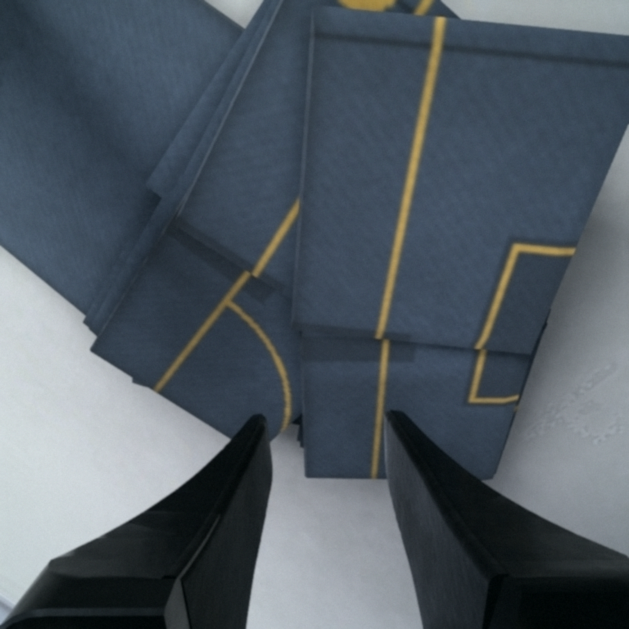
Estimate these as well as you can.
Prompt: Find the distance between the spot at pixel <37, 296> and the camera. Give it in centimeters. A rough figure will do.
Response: 17cm

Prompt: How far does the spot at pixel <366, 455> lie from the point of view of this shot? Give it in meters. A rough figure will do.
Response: 0.15m

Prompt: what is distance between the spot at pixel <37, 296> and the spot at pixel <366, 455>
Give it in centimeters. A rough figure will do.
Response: 17cm

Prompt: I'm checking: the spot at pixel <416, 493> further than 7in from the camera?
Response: no

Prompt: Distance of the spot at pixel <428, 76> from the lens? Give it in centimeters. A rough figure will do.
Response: 9cm

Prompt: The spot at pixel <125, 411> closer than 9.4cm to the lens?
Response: no

